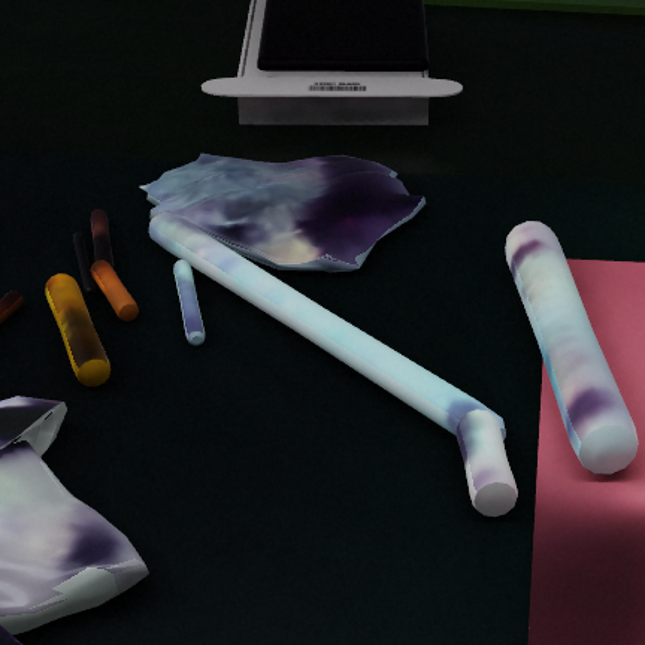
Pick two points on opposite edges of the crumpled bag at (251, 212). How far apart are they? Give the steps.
True size ≈ 15.6 cm
Opposite edges: (150, 211), (416, 214)
Size in pixels = √((416 − 150)² + (214 − 211)²) = 266 px
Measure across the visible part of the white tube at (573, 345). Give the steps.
True size ≈ 2.9 cm
Opposite edges: (543, 358), (595, 336)
Size in pixels = √((595 − 543)² + (358 − 336)²) = 56 px
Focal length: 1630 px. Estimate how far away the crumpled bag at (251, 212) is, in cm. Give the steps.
Distance = focal length × true size / size in pixels = 1630 × 15.6 / 266 = 95.6 cm
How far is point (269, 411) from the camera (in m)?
0.81
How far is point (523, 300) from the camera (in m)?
0.88
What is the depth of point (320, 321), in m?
0.85
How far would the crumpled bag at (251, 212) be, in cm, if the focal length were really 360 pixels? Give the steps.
Distance = focal length × true size / size in pixels = 360 × 15.6 / 266 = 21.1 cm
